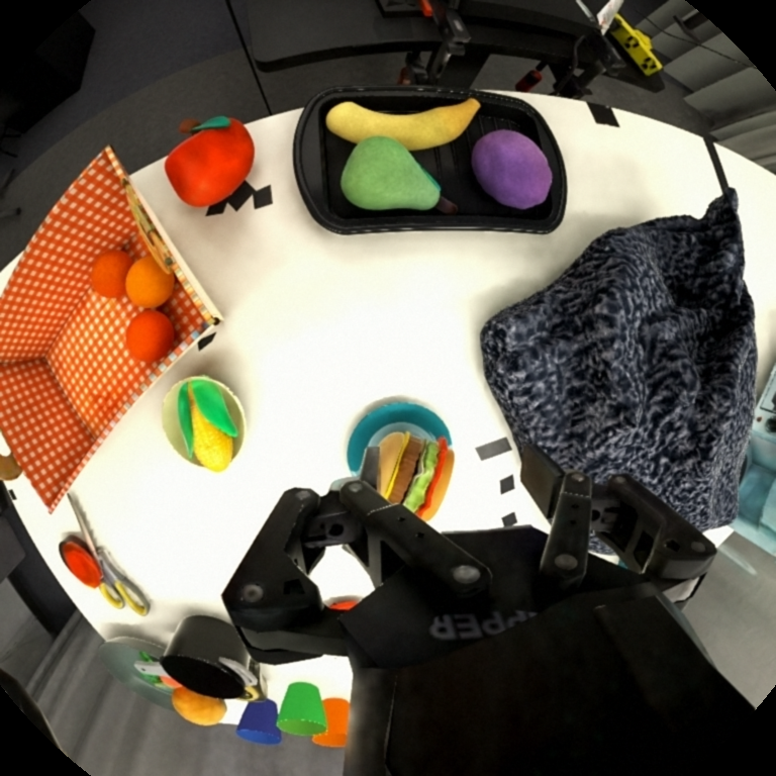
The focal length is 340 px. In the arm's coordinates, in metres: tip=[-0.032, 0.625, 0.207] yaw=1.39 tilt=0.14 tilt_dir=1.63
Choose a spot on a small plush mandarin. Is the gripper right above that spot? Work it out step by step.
Small plush mandarin: pixel (110, 273)
Where the gripper would land: (404, 397)
Error right in the image ≈ -0.260 m
Error up in the image ≈ 0.126 m
Image right, in the arm's axes = (cos(yaw), sin(yaw)) = (cos(1.39), sin(1.39)) = (0.180, 0.984)
Image up, in the arm's axes = (-sin(yaw), cos(yaw)) = (-0.984, 0.180)
Move = error right · image right + error up · image up = -0.260 · (0.180, 0.984) + 0.126 · (-0.984, 0.180) = (-0.171, -0.233) m
Target = tip + move = (-0.032, 0.625) + (-0.171, -0.233) = (-0.203, 0.392) m
Length of the move = √((-0.171)² + (-0.233)²) = 0.289 m
Lined up (within 0.02 m)? 0.289 ≥ 0.02, so no
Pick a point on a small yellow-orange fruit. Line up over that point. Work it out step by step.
Small yellow-orange fruit: pixel (154, 286)
Where the gripper would land: (404, 397)
Error right in the image ≈ -0.212 m
Error up in the image ≈ 0.109 m
Image right, in the arm's axes = (cos(yaw), sin(yaw)) = (cos(1.39), sin(1.39)) = (0.180, 0.984)
Image up, in the arm's axes = (-sin(yaw), cos(yaw)) = (-0.984, 0.180)
Move = error right · image right + error up · image up = -0.212 · (0.180, 0.984) + 0.109 · (-0.984, 0.180) = (-0.145, -0.189) m
Target = tip + move = (-0.032, 0.625) + (-0.145, -0.189) = (-0.177, 0.436) m
Length of the move = √((-0.145)² + (-0.189)²) = 0.238 m
Lined up already (within 0.02 m)? 0.238 ≥ 0.02, so no
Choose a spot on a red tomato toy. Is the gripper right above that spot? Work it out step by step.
Red tomato toy: pixel (207, 182)
Where the gripper would land: (404, 397)
Error right in the image ≈ -0.160 m
Error up in the image ≈ 0.184 m
Image right, in the arm's axes = (cos(yaw), sin(yaw)) = (cos(1.39), sin(1.39)) = (0.180, 0.984)
Image up, in the arm's axes = (-sin(yaw), cos(yaw)) = (-0.984, 0.180)
Move = error right · image right + error up · image up = -0.160 · (0.180, 0.984) + 0.184 · (-0.984, 0.180) = (-0.210, -0.124) m
Target = tip + move = (-0.032, 0.625) + (-0.210, -0.124) = (-0.242, 0.501) m
Length of the move = √((-0.210)² + (-0.124)²) = 0.244 m
Lined up (within 0.02 m)? 0.244 ≥ 0.02, so no
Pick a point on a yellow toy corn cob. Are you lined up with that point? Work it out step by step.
Yellow toy corn cob: pixel (195, 396)
Where the gripper would land: (404, 397)
Error right in the image ≈ -0.179 m
Error up in the image ≈ 0.015 m
Image right, in the arm's axes = (cos(yaw), sin(yaw)) = (cos(1.39), sin(1.39)) = (0.180, 0.984)
Image up, in the arm's axes = (-sin(yaw), cos(yaw)) = (-0.984, 0.180)
Move = error right · image right + error up · image up = -0.179 · (0.180, 0.984) + 0.015 · (-0.984, 0.180) = (-0.047, -0.173) m
Target = tip + move = (-0.032, 0.625) + (-0.047, -0.173) = (-0.079, 0.452) m
Length of the move = √((-0.047)² + (-0.173)²) = 0.179 m
Lined up (within 0.02 m)? 0.179 ≥ 0.02, so no
